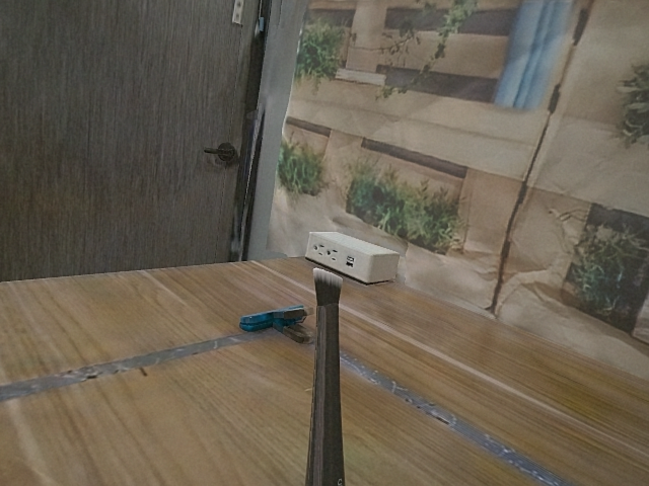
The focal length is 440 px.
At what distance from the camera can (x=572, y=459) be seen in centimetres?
31.7

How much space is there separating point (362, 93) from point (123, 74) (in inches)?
51.48

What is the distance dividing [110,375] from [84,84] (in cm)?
157.9

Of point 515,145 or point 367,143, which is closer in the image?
point 515,145

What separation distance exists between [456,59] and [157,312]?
0.492 metres

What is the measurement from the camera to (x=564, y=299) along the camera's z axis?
522 millimetres

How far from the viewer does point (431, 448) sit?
0.304 metres

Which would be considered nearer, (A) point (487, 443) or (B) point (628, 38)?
(A) point (487, 443)

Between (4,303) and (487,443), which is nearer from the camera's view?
(487,443)

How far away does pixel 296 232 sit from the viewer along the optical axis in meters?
0.904

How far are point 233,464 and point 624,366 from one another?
45.7cm

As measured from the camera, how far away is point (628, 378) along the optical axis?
18.55 inches

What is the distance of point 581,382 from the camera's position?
44.4cm

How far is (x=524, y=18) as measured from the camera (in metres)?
0.522

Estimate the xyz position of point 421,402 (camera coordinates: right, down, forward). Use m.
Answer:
(0.079, 0.130, 0.360)

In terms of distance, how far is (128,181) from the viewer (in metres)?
1.778

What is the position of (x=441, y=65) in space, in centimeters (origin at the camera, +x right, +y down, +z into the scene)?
(16.2, -24.6, 61.0)
